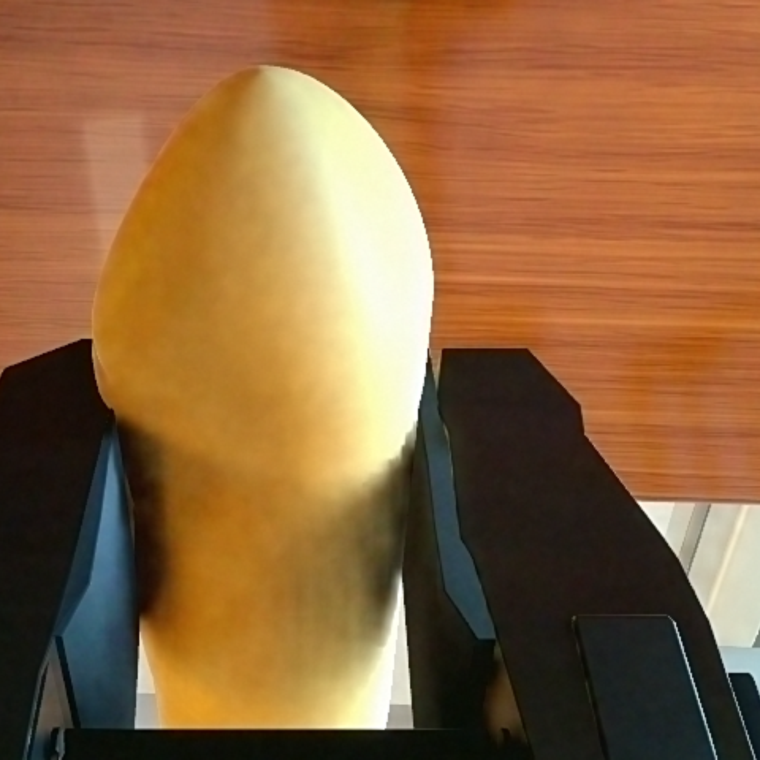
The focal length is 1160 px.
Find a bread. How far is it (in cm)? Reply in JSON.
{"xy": [262, 486], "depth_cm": 9.5}
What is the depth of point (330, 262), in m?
0.09
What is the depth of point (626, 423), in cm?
20.7
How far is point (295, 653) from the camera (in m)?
0.11
